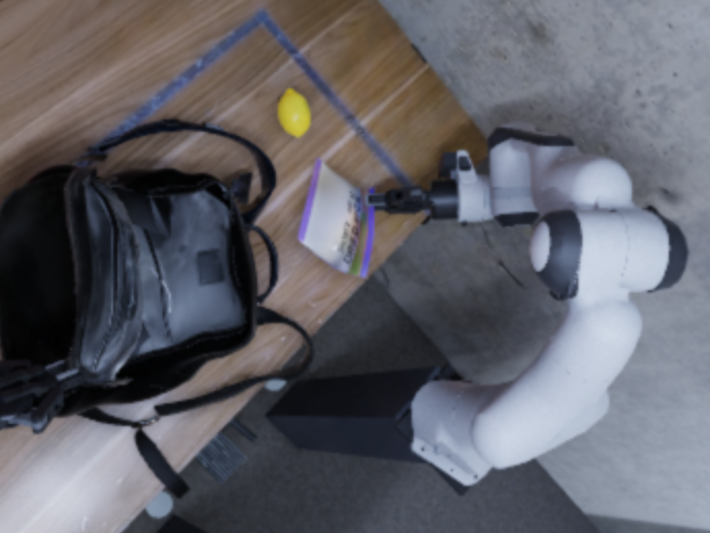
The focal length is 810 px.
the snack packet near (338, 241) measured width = 0.13 meters
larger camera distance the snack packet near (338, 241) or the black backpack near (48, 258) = the snack packet
